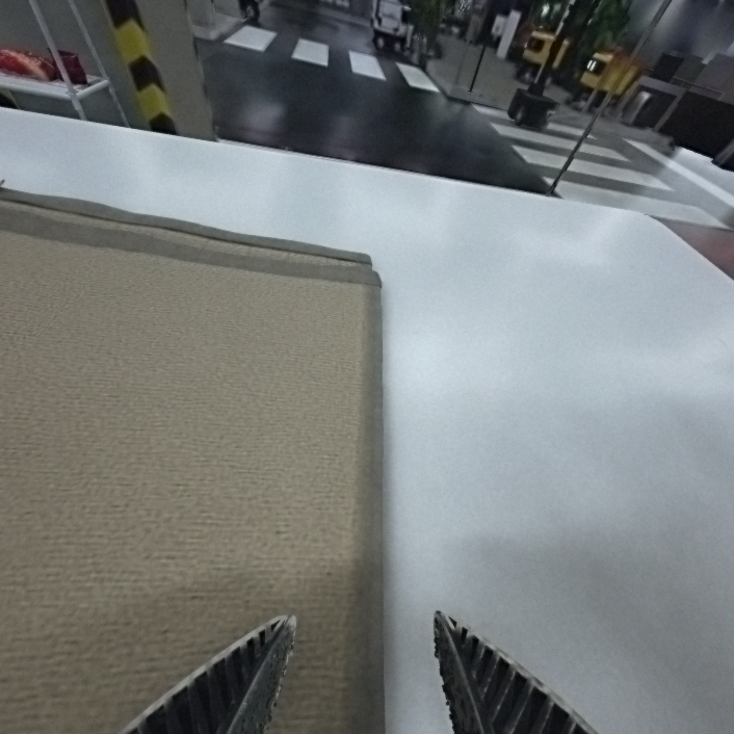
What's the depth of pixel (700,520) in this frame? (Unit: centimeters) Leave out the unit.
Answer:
15.4
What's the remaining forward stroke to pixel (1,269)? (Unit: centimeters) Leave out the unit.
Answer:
9.5
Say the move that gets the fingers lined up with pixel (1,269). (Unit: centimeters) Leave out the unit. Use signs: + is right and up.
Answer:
(-20.3, 11.4)
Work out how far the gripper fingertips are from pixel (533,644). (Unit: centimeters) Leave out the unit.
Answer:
7.9
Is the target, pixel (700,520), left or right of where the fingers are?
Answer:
right
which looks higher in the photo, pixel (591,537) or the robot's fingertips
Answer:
pixel (591,537)
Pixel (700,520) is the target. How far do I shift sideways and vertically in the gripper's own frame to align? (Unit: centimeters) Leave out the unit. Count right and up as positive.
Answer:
(17.9, -2.0)
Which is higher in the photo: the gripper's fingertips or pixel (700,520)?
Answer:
pixel (700,520)
